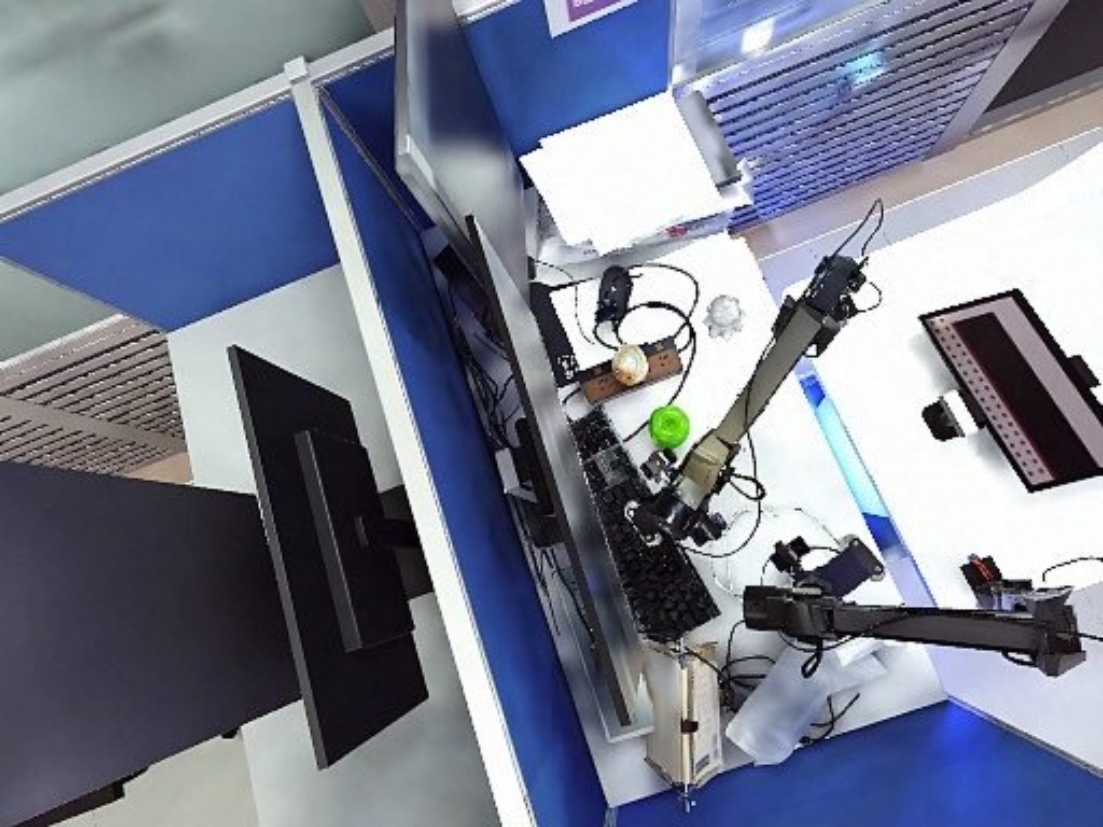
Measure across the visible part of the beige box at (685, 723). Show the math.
Physical span ≈ 10.9 cm
Edges: (653, 724), (719, 723)
Span in the image = √((719 − 653)² + (724 − 723)²) = 66 px
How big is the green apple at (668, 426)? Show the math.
Physical span ≈ 7.9 cm
Edges: (653, 411), (684, 442)
Span in the image = √((684 − 653)² + (442 − 411)²) = 44 px
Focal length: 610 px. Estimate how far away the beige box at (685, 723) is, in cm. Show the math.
Distance = focal length × physical span ÷ span in the image = 610 × 10.9 ÷ 66 = 100.7 cm
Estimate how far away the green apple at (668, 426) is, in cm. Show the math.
Distance = focal length × physical span ÷ span in the image = 610 × 7.9 ÷ 44 = 109.5 cm
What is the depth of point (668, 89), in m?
1.195
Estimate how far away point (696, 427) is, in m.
1.161
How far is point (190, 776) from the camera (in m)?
1.906
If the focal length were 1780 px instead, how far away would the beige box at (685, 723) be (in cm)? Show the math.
Distance = focal length × physical span ÷ span in the image = 1780 × 10.9 ÷ 66 = 294.0 cm
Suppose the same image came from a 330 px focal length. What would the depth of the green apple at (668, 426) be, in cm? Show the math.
Distance = focal length × physical span ÷ span in the image = 330 × 7.9 ÷ 44 = 59.2 cm
